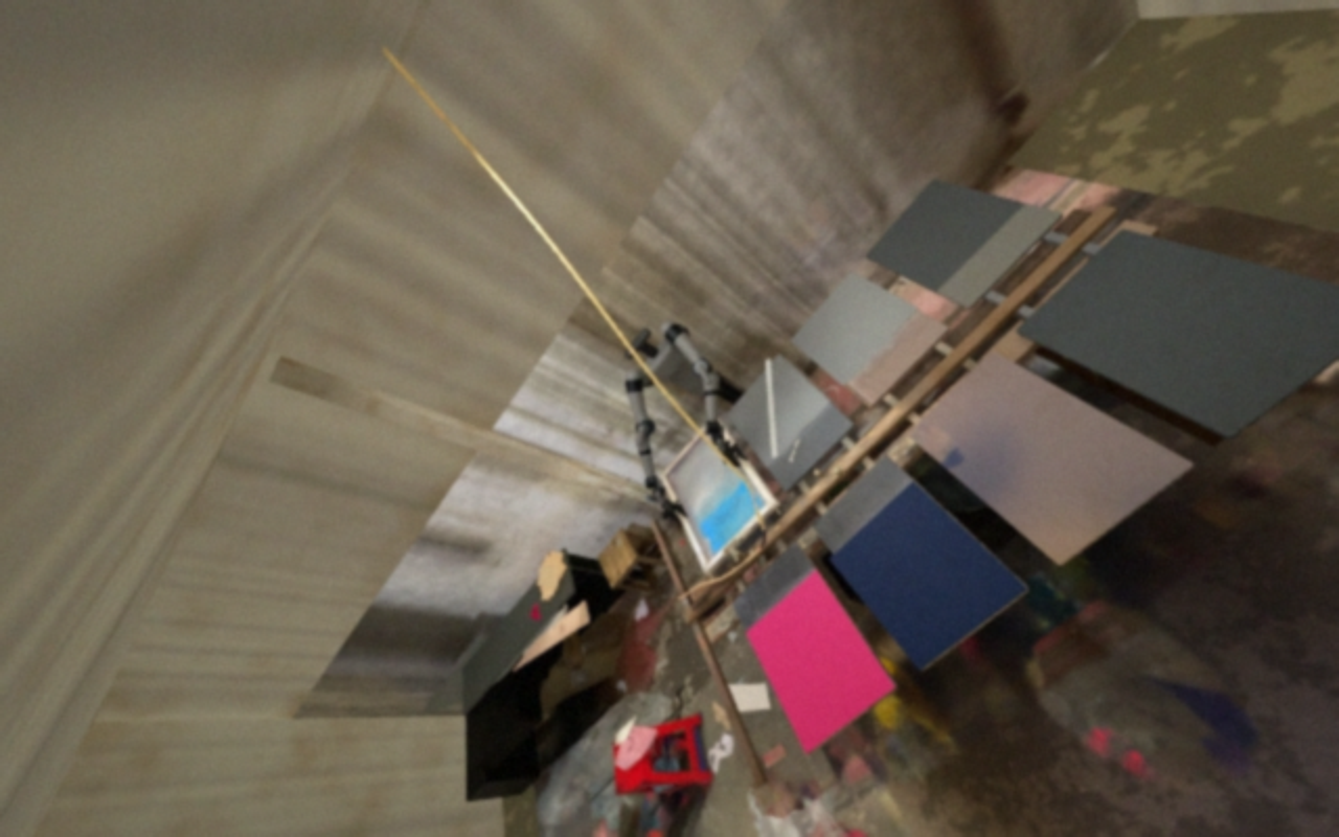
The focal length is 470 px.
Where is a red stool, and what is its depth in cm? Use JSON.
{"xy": [662, 779], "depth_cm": 263.8}
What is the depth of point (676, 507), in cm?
239.0
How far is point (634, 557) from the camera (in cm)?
323.8
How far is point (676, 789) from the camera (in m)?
2.914
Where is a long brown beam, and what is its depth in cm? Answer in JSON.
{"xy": [1078, 239], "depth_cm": 157.4}
